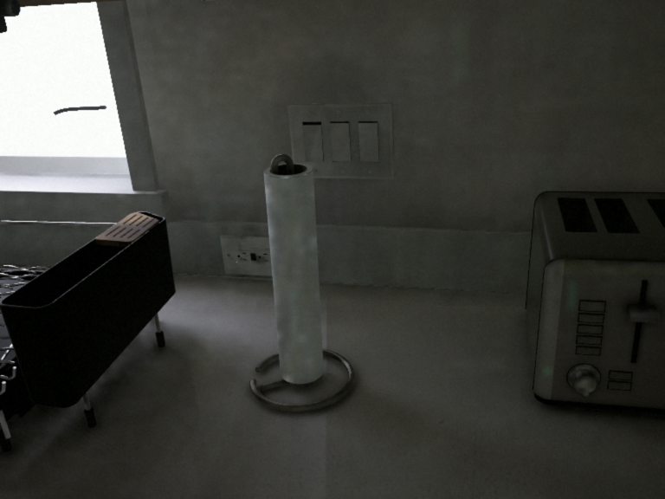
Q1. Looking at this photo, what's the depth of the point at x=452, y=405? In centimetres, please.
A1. 81 cm

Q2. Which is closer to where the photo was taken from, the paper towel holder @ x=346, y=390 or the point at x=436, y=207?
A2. the paper towel holder @ x=346, y=390

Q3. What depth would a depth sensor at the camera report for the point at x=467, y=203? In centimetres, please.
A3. 103 cm

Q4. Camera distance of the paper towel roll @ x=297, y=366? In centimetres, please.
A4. 84 cm

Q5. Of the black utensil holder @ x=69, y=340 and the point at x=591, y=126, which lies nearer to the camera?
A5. the black utensil holder @ x=69, y=340

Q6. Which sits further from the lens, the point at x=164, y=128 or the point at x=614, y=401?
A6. the point at x=164, y=128

